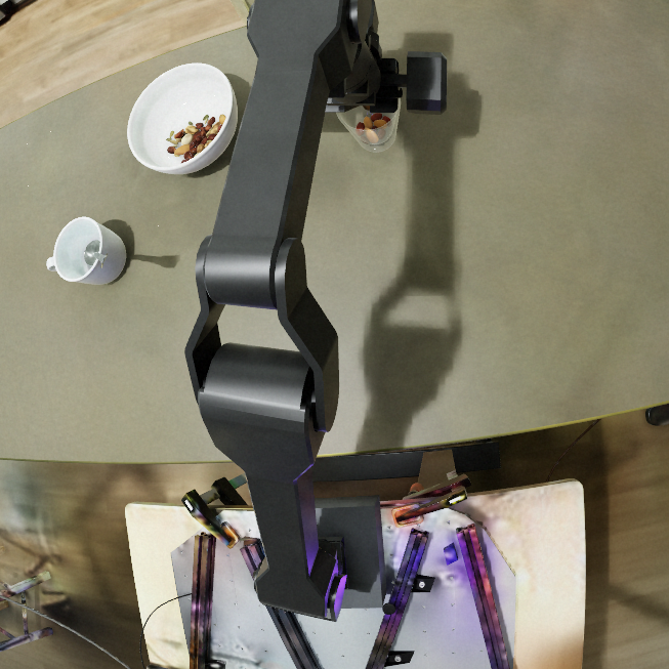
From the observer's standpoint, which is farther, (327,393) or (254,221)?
(327,393)

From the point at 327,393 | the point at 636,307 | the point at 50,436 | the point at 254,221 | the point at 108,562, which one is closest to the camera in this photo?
the point at 254,221

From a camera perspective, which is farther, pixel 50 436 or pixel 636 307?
pixel 50 436

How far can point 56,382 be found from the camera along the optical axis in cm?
65.9

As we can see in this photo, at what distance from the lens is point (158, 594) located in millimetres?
673

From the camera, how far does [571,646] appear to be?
1.765 ft

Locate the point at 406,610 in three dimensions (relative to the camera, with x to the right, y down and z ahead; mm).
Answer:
(101, 376, 585)

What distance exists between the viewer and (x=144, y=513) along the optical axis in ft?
2.256

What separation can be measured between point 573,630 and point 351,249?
0.614 meters

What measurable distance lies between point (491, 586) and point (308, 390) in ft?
1.563

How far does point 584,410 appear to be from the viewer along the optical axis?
0.511m

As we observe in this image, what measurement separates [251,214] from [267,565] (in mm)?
315

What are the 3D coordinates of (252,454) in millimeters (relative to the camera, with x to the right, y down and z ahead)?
(-51, 76, 297)

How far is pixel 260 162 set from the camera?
0.242 meters

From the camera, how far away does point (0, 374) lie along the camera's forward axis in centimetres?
68.9

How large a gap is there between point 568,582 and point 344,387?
1.361 feet

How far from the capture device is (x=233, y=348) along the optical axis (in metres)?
0.288
